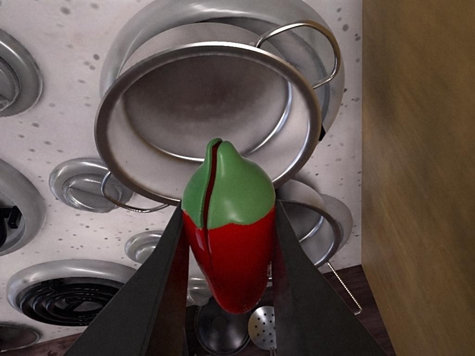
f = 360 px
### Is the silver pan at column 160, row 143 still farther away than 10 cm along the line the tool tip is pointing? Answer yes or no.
No

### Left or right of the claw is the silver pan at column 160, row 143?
Left

